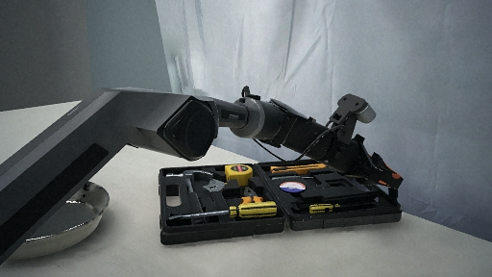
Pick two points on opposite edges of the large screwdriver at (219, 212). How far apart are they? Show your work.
Physical size ≈ 16.7 cm
Edges: (175, 216), (276, 208)
Apparent size = √((276 − 175)² + (216 − 208)²) = 101 px
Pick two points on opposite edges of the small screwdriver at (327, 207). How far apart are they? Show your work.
Physical size ≈ 5.6 cm
Edges: (309, 209), (339, 206)
Apparent size = √((339 − 309)² + (209 − 206)²) = 30 px
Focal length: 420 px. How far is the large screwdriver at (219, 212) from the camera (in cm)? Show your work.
Depth = focal length × physical size ÷ apparent size = 420 × 16.7 ÷ 101 = 69.4 cm
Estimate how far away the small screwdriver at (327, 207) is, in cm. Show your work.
Depth = focal length × physical size ÷ apparent size = 420 × 5.6 ÷ 30 = 78.4 cm
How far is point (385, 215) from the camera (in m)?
0.726
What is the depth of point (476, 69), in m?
0.735
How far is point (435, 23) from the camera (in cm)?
76.5
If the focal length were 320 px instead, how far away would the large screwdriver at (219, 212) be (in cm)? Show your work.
Depth = focal length × physical size ÷ apparent size = 320 × 16.7 ÷ 101 = 52.9 cm
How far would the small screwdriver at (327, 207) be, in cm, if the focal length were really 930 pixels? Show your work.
Depth = focal length × physical size ÷ apparent size = 930 × 5.6 ÷ 30 = 173.6 cm
